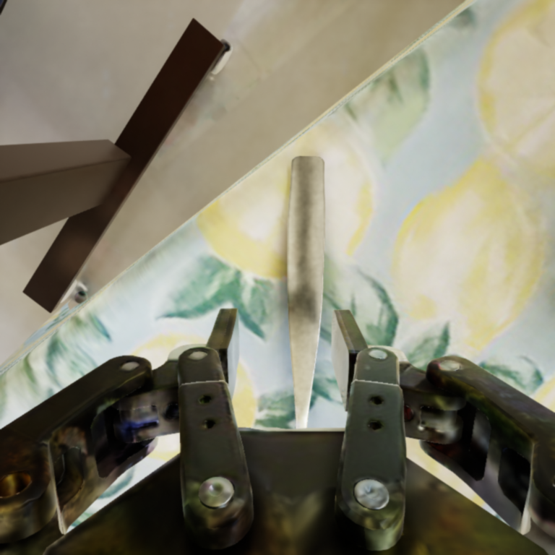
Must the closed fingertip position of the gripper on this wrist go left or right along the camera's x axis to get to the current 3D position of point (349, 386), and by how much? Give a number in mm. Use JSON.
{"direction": "right", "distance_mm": 19}

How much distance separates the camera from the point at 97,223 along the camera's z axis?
86.6 centimetres

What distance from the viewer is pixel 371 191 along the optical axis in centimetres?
18.8

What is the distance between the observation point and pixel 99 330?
0.694 feet

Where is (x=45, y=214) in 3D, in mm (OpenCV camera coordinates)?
(-323, -87, 612)

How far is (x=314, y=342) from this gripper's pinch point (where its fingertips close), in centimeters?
2.8

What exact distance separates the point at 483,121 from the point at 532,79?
23mm

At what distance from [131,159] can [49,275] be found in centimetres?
30.1

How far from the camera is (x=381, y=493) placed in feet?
0.234

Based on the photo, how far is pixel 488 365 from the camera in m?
0.212

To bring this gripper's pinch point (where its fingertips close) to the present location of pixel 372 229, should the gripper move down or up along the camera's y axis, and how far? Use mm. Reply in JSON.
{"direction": "up", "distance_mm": 42}

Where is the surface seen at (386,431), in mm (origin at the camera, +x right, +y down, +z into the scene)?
(22, 30, 87)

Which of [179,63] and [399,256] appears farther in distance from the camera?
[179,63]

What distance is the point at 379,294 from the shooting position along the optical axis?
0.661ft

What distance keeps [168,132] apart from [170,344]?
27.17 inches

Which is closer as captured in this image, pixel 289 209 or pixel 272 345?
pixel 289 209

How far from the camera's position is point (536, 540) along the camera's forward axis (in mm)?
78

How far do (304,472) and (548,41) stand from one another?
7.17 inches

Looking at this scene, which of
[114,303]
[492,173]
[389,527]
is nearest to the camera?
[389,527]

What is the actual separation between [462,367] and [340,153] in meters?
0.102

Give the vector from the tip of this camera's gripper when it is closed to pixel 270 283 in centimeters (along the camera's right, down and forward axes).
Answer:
(-0.6, -1.9, 2.8)

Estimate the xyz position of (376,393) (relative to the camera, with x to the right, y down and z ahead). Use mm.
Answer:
(23, 26, 100)

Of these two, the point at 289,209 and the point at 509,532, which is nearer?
the point at 509,532

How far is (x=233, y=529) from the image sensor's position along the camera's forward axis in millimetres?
68

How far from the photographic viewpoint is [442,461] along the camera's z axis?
120mm

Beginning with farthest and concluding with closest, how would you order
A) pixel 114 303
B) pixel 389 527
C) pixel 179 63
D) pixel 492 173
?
pixel 179 63 > pixel 114 303 > pixel 492 173 > pixel 389 527

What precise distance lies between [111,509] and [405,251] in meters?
0.155
